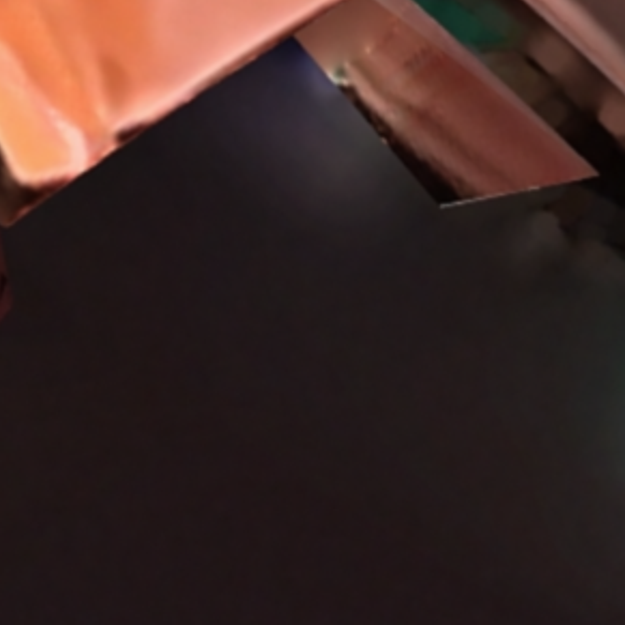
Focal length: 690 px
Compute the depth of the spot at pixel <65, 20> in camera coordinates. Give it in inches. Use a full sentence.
Seen from the camera, the spot at pixel <65, 20> lies at a depth of 4.6 inches.
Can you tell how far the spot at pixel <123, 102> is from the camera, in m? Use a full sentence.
The range from the camera to the spot at pixel <123, 102> is 0.125 meters.
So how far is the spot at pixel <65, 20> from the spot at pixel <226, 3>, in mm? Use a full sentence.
The real-world distance between the spot at pixel <65, 20> and the spot at pixel <226, 3> is approximately 32 millimeters.
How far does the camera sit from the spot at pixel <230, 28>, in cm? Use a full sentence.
Measured from the camera, the spot at pixel <230, 28> is 11.7 centimeters away.
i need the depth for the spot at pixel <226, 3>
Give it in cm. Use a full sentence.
From the lens, the spot at pixel <226, 3> is about 11.4 centimeters away.
